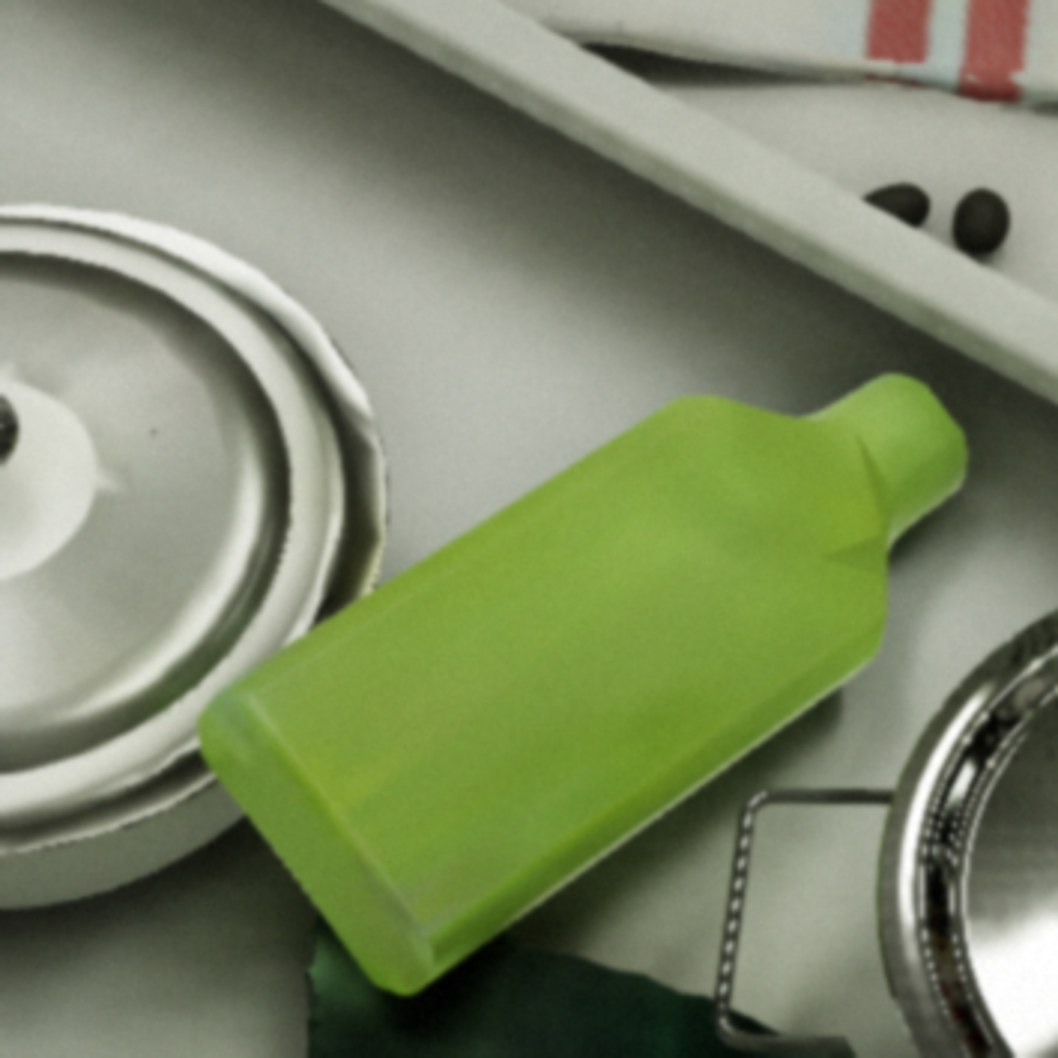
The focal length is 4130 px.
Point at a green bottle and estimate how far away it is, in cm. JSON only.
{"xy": [533, 644], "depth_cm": 51.6}
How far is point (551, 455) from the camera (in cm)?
57.5
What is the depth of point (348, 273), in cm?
59.1
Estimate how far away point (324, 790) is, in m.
0.493
